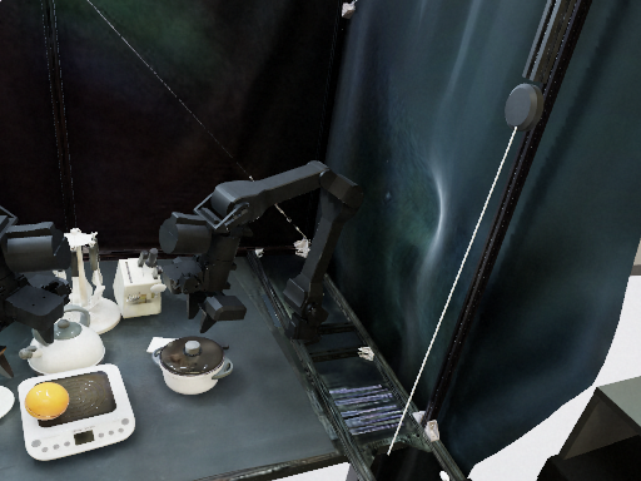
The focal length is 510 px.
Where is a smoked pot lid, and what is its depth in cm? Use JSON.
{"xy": [180, 356], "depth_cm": 98.5}
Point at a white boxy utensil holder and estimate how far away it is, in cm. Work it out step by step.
Location: (129, 276)
Opposite edges: (134, 258), (139, 315)
Size in pixels = √((139 − 134)² + (315 − 258)²) = 57 px
Physical size ≈ 13.2 cm
Depth = focal length × physical size ÷ size in pixels = 510 × 13.2 ÷ 57 = 118.1 cm
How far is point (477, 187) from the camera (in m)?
0.871
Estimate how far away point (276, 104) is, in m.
1.301
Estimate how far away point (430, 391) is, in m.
1.124
